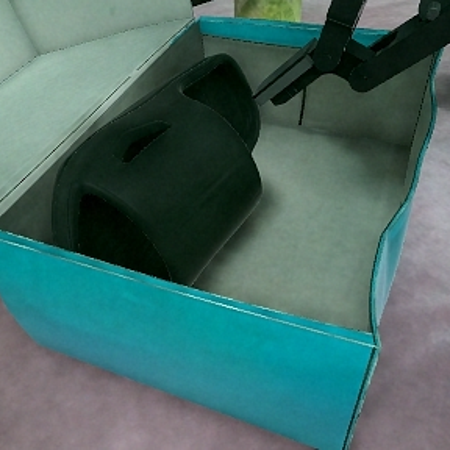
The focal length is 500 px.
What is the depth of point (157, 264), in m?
0.322
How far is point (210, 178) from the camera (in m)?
0.304
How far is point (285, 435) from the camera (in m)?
0.262
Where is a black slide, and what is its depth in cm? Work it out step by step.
Location: (207, 174)
Opposite edges: (108, 122), (237, 228)
Size in pixels = sqrt((237 - 108)^2 + (228 - 122)^2) = 167 px
Physical size ≈ 10.4 cm
Depth = focal length * physical size / size in pixels = 500 * 10.4 / 167 = 31.1 cm
